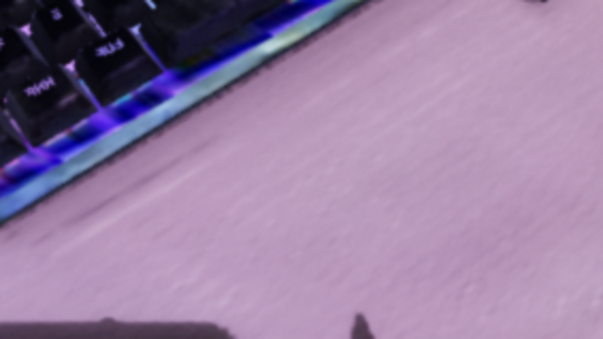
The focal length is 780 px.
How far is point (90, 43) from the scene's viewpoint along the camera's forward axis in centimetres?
24.3

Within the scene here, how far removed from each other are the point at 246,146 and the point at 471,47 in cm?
9.2

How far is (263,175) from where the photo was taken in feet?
0.842

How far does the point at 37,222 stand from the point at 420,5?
0.158m

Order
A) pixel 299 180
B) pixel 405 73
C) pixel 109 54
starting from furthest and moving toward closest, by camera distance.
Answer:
pixel 405 73 > pixel 299 180 > pixel 109 54

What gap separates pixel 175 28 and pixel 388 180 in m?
0.085

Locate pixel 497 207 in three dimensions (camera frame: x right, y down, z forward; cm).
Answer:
(6.4, 1.2, 25.7)

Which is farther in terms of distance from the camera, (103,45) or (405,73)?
(405,73)

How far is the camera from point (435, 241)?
0.820 feet

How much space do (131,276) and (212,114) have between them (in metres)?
0.062

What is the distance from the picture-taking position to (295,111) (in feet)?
0.881

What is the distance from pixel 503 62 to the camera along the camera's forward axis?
0.284m

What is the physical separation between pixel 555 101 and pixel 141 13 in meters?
0.146

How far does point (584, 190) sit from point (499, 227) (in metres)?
0.033

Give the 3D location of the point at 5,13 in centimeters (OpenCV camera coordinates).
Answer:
(-9.2, -4.8, 23.9)

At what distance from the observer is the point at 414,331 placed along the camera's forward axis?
23.6cm

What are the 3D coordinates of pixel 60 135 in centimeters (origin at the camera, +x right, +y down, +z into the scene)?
(-7.5, -1.1, 24.1)

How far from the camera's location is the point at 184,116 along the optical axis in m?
0.265

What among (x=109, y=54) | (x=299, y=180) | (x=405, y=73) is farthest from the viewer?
(x=405, y=73)

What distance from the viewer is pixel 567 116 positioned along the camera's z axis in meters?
0.275

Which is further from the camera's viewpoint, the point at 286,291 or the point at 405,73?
the point at 405,73

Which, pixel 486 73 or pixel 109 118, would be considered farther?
pixel 486 73

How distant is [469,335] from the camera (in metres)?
0.237
